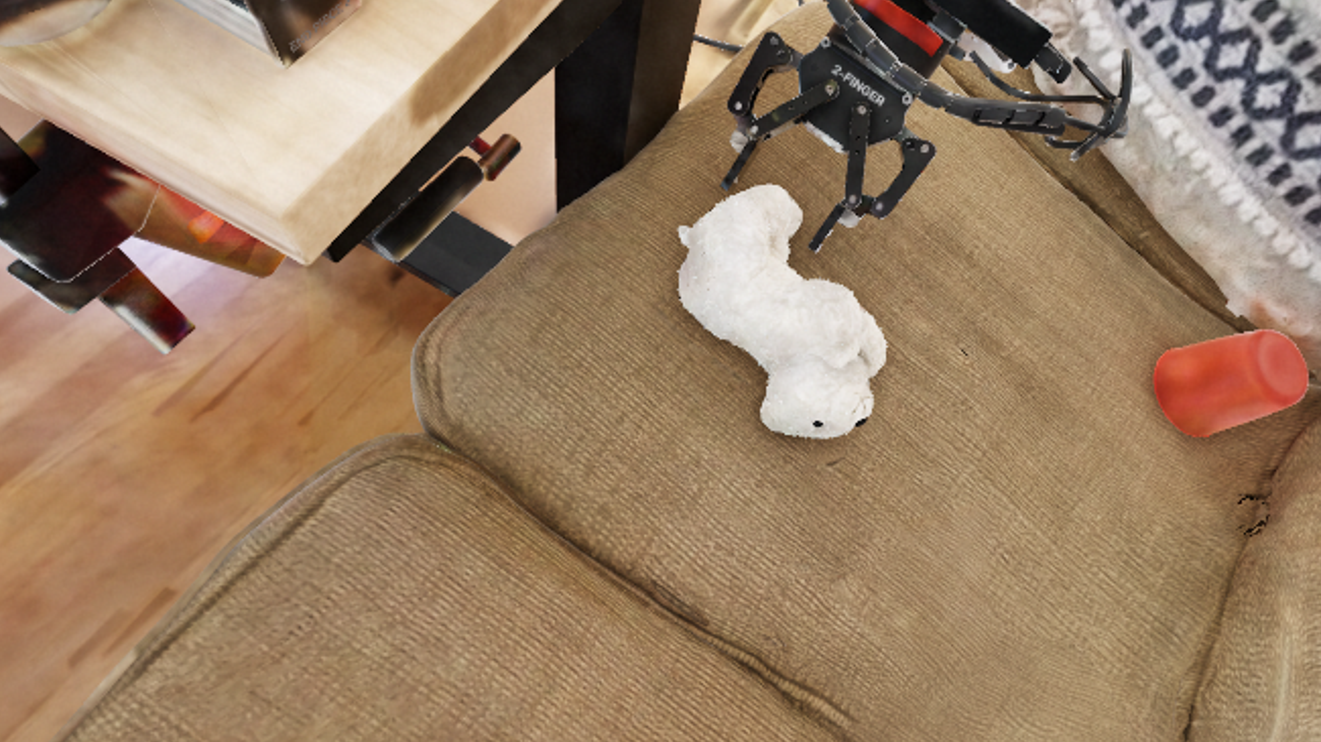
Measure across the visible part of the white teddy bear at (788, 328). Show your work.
Physical size ~ 16.6 cm
Endpoints: (709, 210), (854, 426)
Size in pixels = sqrt((854 - 709)**2 + (426 - 210)**2) = 260 px
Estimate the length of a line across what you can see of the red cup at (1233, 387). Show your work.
Physical size ~ 6.8 cm
Endpoints: (1217, 338), (1245, 422)
Size in pixels = sqrt((1245 - 1217)**2 + (422 - 338)**2) = 89 px
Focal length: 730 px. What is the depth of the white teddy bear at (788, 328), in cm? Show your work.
Distance from the camera = focal length * physical size / size in pixels = 730 * 16.6 / 260 = 46.6 cm
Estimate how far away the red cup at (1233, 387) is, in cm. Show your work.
Distance from the camera = focal length * physical size / size in pixels = 730 * 6.8 / 89 = 55.8 cm
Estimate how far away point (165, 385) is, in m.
0.864
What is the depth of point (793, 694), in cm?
46.6
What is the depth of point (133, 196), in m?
0.284
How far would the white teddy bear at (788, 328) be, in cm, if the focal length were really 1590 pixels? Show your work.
Distance from the camera = focal length * physical size / size in pixels = 1590 * 16.6 / 260 = 101.5 cm
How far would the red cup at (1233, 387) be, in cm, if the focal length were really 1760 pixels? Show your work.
Distance from the camera = focal length * physical size / size in pixels = 1760 * 6.8 / 89 = 134.5 cm
